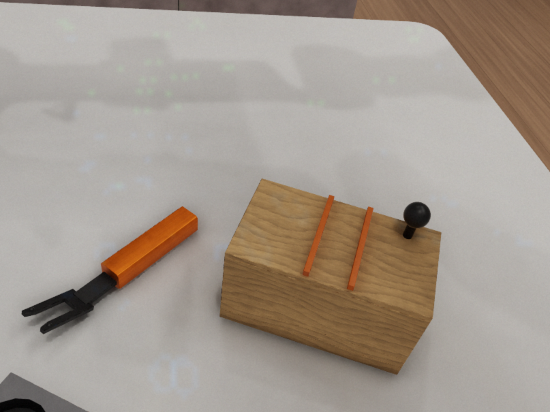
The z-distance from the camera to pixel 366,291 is 23.3 cm.
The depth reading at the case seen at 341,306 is 24.0 cm.
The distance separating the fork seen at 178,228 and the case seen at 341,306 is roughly 11.1 cm.
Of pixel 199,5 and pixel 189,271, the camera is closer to pixel 189,271.
